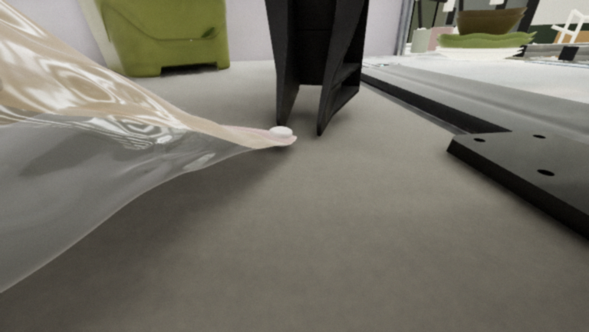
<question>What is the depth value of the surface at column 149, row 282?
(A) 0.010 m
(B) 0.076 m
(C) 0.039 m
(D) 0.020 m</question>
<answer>(B)</answer>
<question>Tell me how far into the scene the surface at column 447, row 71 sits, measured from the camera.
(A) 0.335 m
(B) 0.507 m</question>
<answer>(B)</answer>
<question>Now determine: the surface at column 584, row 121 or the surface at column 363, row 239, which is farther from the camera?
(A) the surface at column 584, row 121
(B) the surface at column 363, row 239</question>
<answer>(A)</answer>
